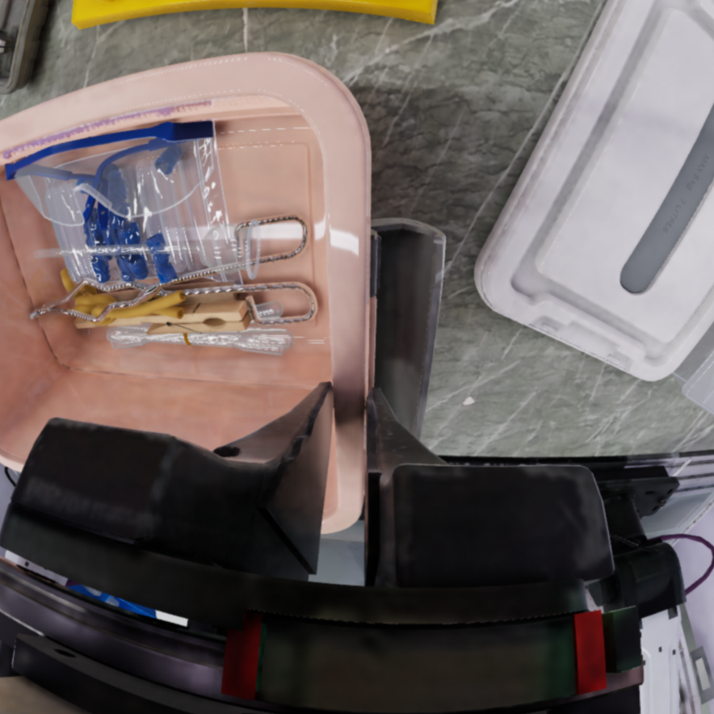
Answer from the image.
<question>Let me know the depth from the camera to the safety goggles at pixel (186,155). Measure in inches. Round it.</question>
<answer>8 inches</answer>
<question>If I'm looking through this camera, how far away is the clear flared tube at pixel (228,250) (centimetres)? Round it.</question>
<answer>22 centimetres</answer>
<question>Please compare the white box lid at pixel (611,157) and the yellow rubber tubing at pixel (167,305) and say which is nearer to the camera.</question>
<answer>The white box lid</answer>
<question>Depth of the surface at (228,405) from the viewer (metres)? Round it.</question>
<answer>0.26 metres</answer>
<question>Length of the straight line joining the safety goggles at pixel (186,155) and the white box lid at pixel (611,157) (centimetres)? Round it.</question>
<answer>25 centimetres</answer>
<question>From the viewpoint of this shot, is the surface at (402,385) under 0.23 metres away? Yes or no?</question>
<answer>Yes</answer>
